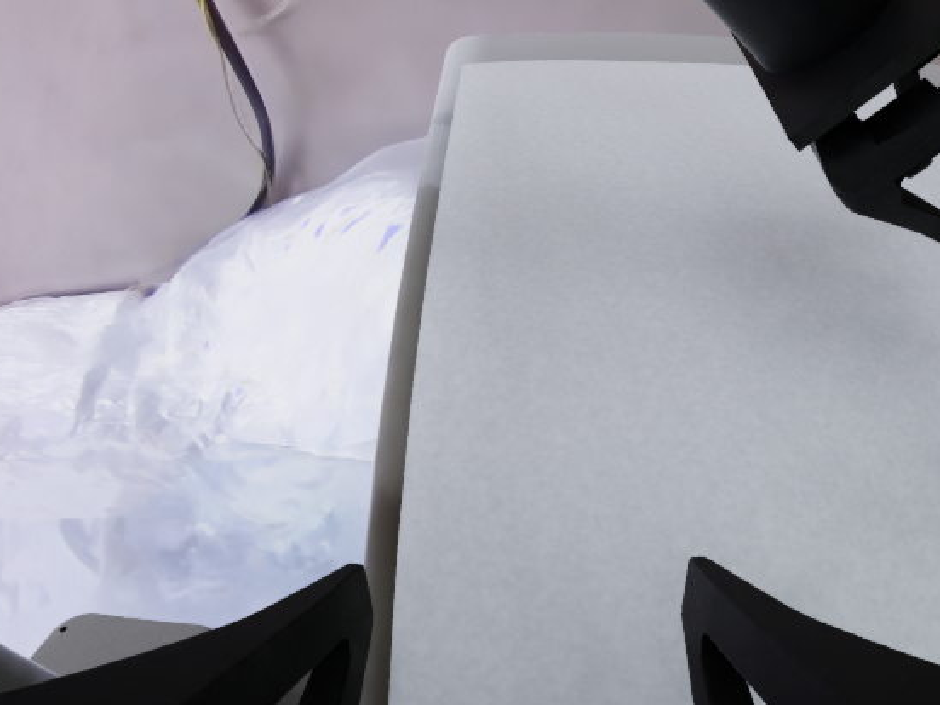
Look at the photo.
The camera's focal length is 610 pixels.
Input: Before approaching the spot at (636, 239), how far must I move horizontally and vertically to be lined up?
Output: 4.3 cm to the right, 4.1 cm up
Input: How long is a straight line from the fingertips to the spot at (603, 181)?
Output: 23.0 cm
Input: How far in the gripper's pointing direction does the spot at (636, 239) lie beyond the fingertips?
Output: 17.6 cm
